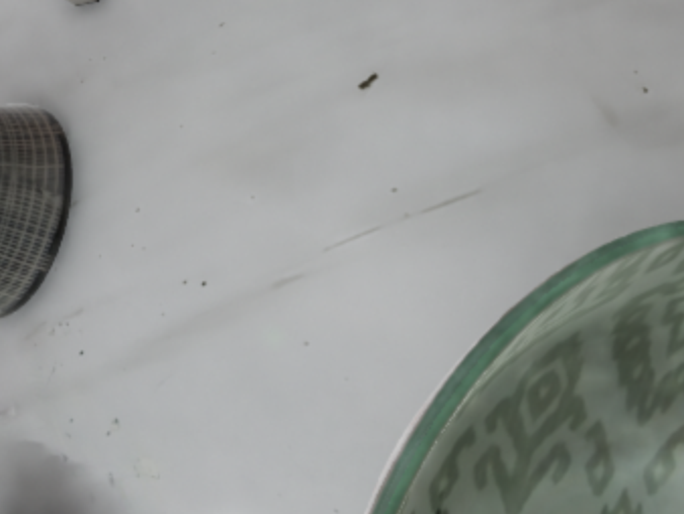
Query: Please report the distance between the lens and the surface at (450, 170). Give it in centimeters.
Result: 20.7
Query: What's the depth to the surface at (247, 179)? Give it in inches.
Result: 9.4
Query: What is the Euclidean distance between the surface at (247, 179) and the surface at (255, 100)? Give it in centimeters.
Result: 3.3
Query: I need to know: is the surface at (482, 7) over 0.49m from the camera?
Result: No.
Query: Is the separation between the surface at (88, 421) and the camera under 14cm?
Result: No.
